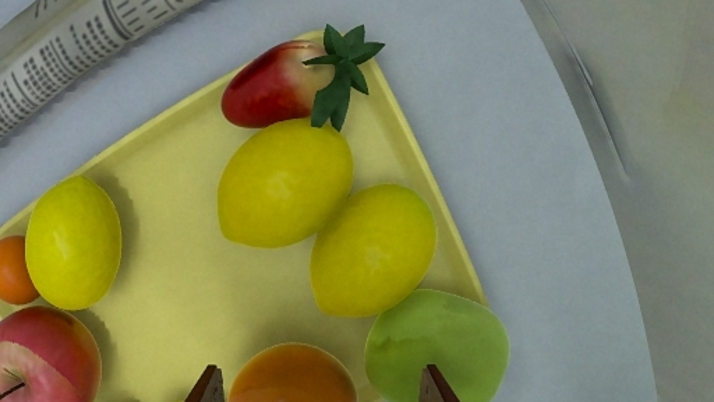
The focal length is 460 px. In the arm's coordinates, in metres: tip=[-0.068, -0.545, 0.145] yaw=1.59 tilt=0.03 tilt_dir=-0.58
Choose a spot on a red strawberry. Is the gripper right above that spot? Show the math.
Red strawberry: pixel (253, 103)
Where the gripper would land: (323, 302)
Error right in the picture ≈ -0.034 m
Error up in the picture ≈ 0.115 m
Picture right, in the arm's axes = (cos(yaw), sin(yaw)) = (cos(1.59), sin(1.59)) = (-0.019, 1.000)
Picture up, in the arm's axes = (-sin(yaw), cos(yaw)) = (-1.000, -0.019)
Move = error right × picture right + error up × picture up = -0.034 × (-0.019, 1.000) + 0.115 × (-1.000, -0.019) = (-0.114, -0.036) m
Target = tip + move = (-0.068, -0.545) + (-0.114, -0.036) = (-0.182, -0.581) m
Length of the move = √((-0.114)² + (-0.036)²) = 0.120 m
Lined up (within 0.02 m)? 0.120 ≥ 0.02, so no
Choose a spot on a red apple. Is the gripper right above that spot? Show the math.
Red apple: pixel (56, 351)
Where the gripper would land: (323, 302)
Error right in the picture ≈ -0.153 m
Error up in the picture ≈ -0.015 m
Picture right, in the arm's axes = (cos(yaw), sin(yaw)) = (cos(1.59), sin(1.59)) = (-0.019, 1.000)
Picture up, in the arm's axes = (-sin(yaw), cos(yaw)) = (-1.000, -0.019)
Move = error right × picture right + error up × picture up = -0.153 × (-0.019, 1.000) + (-0.015) × (-1.000, -0.019) = (0.018, -0.153) m
Target = tip + move = (-0.068, -0.545) + (0.018, -0.153) = (-0.050, -0.698) m
Length of the move = √(0.018² + (-0.153)²) = 0.154 m
Lined up (within 0.02 m)? 0.154 ≥ 0.02, so no
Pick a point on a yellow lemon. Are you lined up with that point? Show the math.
Yellow lemon: pixel (396, 218)
Where the gripper would land: (323, 302)
Error right in the picture ≈ 0.035 m
Error up in the picture ≈ 0.060 m
Picture right, in the arm's axes = (cos(yaw), sin(yaw)) = (cos(1.59), sin(1.59)) = (-0.019, 1.000)
Picture up, in the arm's axes = (-sin(yaw), cos(yaw)) = (-1.000, -0.019)
Move = error right × picture right + error up × picture up = 0.035 × (-0.019, 1.000) + 0.060 × (-1.000, -0.019) = (-0.061, 0.034) m
Target = tip + move = (-0.068, -0.545) + (-0.061, 0.034) = (-0.129, -0.511) m
Length of the move = √((-0.061)² + 0.034²) = 0.070 m
Lined up (within 0.02 m)? 0.070 ≥ 0.02, so no
